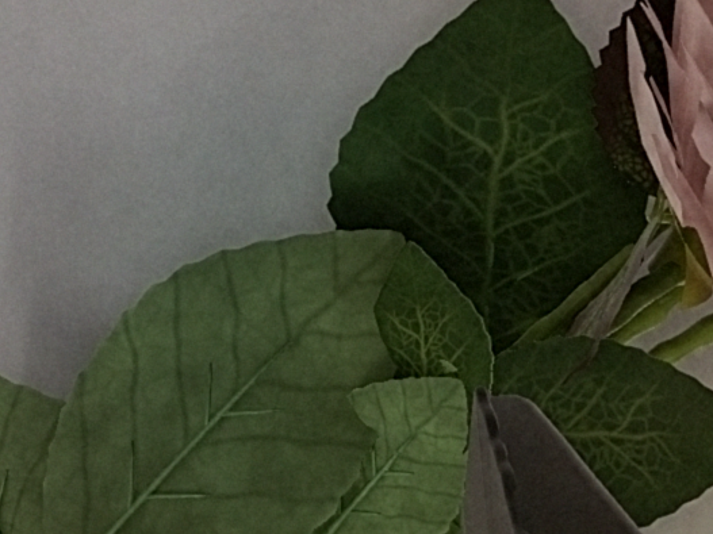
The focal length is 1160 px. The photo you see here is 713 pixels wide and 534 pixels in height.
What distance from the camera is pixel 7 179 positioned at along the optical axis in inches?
7.85

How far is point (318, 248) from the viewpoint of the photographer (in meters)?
0.144

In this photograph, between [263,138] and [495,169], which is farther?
[263,138]

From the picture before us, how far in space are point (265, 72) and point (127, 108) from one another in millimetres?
25

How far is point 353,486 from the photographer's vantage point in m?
0.138

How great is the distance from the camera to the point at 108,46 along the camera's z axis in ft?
0.660

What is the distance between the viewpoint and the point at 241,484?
139 mm

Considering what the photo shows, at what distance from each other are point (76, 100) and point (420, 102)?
0.076 m

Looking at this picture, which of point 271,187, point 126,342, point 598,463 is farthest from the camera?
point 271,187

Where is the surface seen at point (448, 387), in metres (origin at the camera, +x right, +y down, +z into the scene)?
(0.011, 0.014, 0.133)

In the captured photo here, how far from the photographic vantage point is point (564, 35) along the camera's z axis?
0.468ft

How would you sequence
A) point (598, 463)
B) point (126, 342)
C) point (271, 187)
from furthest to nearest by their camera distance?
point (271, 187) > point (126, 342) > point (598, 463)

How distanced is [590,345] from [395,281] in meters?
0.025

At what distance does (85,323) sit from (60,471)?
0.048m

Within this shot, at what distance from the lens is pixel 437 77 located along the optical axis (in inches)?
5.86

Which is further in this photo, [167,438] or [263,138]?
[263,138]

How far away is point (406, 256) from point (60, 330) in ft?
0.253

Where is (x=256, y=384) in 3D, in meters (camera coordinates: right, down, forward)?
(-0.012, 0.014, 0.142)

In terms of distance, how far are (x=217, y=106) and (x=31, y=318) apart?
4.6cm

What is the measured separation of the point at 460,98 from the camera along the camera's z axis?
5.87 inches

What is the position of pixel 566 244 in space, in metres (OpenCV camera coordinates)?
(0.027, -0.003, 0.148)

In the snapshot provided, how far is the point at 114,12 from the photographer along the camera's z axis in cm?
20.3
